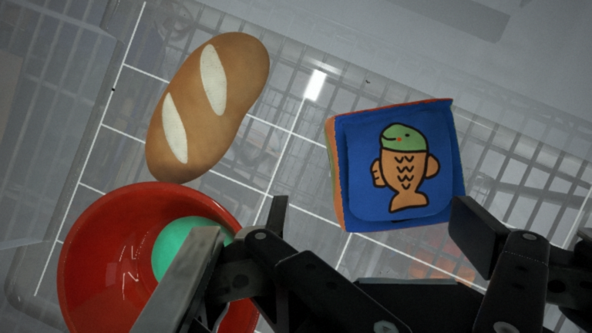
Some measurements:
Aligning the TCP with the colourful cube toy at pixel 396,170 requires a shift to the right.
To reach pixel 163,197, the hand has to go left.
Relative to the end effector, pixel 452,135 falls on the right.
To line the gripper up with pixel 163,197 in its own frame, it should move 15 centimeters to the left and 4 centimeters down.
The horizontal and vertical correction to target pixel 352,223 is 0 centimeters to the left and 3 centimeters down.
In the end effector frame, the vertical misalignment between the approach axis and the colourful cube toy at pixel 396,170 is 1 centimeter up.
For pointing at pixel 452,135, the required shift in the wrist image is up.
